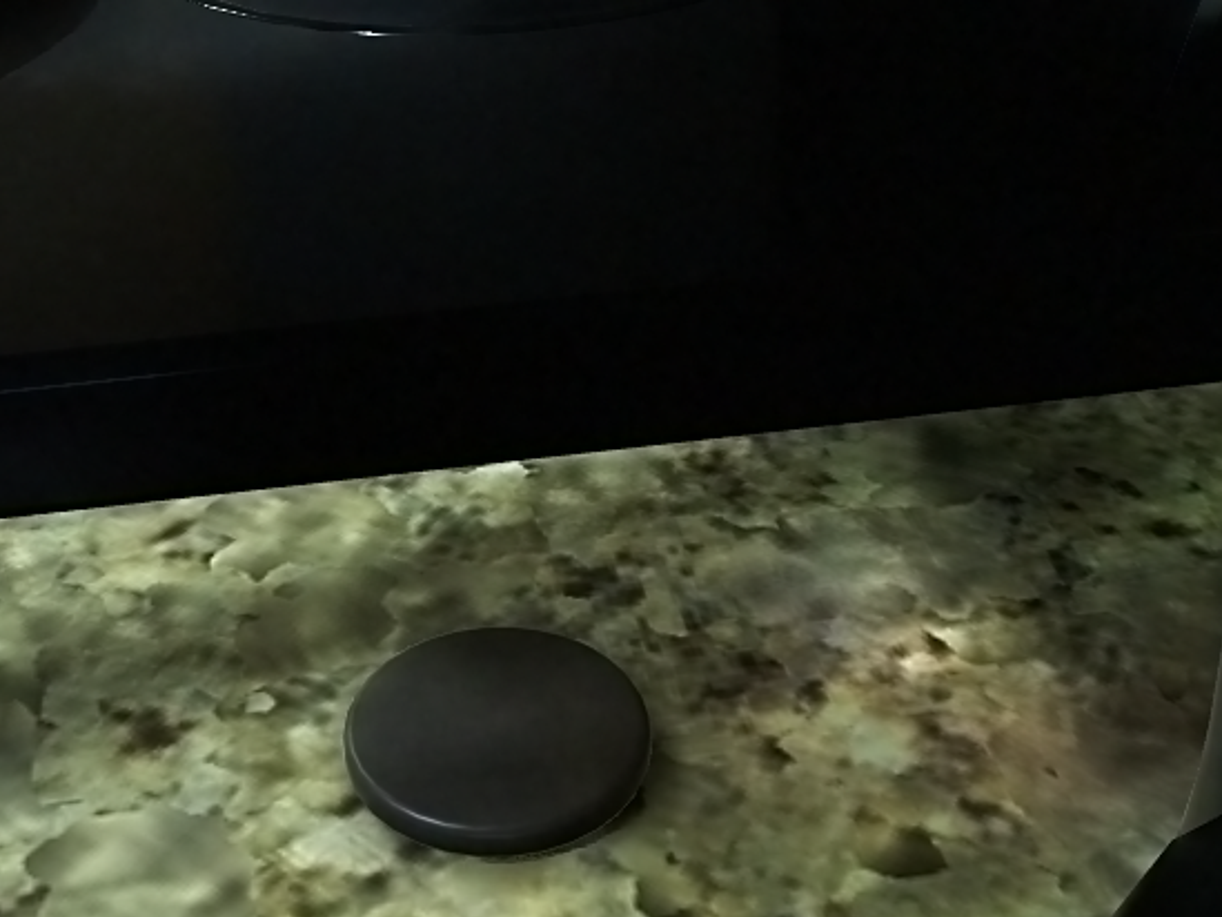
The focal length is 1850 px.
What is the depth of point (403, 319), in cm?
38.3
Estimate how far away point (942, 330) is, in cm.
39.2
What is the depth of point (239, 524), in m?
0.351
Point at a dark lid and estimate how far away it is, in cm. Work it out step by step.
Location: (437, 764)
Opposite edges: (342, 741), (652, 741)
Span in the image = 652 - 342 = 310 px
Actual span ≈ 4.8 cm
Distance = focal length * actual span / span in the image = 1850 * 4.8 / 310 = 28.6 cm
